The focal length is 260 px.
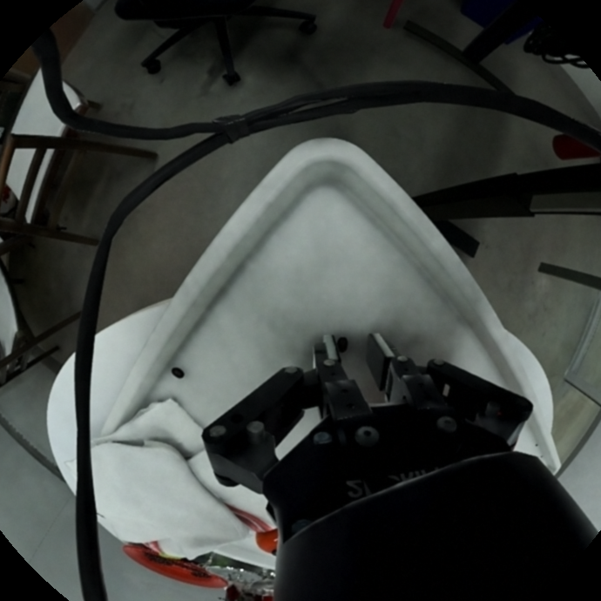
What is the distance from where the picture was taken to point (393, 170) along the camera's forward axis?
806mm

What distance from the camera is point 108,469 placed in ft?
0.522

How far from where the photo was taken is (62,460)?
0.760 feet

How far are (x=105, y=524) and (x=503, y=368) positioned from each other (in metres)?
0.746

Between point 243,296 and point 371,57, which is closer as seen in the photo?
point 243,296

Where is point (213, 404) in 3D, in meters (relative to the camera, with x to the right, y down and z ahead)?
(-0.069, 0.082, 0.186)

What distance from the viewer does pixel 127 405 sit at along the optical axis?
0.526 feet

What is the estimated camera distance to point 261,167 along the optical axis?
802 millimetres

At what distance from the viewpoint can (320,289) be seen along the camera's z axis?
164 millimetres

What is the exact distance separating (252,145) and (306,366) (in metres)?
0.857

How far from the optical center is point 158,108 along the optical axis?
716 millimetres

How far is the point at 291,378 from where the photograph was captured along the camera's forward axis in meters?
0.110

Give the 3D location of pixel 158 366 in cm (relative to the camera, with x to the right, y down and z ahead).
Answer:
(-10.1, 4.6, 16.0)

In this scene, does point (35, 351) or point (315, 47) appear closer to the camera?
point (315, 47)

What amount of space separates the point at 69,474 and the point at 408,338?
553mm

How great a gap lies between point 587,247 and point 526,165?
78.2 cm

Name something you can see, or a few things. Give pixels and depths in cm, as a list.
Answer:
- white red striped towel [169, 511]: 17.2 cm
- office chair [221, 31]: 52.9 cm
